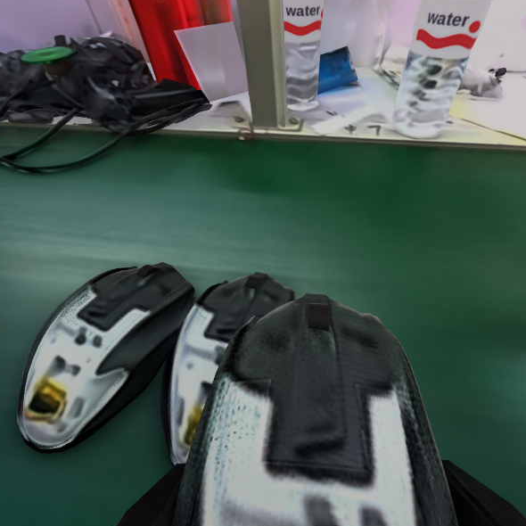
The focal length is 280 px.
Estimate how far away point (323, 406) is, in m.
0.070
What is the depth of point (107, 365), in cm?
15.3
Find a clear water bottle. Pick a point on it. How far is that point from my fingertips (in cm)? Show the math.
Where the fingertips would meet: at (316, 465), depth ≈ 8.0 cm
Clear water bottle: at (450, 7), depth ≈ 27.5 cm
Ahead = object depth − fingertip depth = 27.5 − 8.0 = 19.5 cm
Right of the fingertips ≈ 15.0 cm
Down from the fingertips ≈ -29.1 cm
Total distance = √(ahead² + right² + down²) = √(19.5² + 15.0² + (-29.1)²) = 38.1 cm
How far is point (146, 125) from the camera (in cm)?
40.4
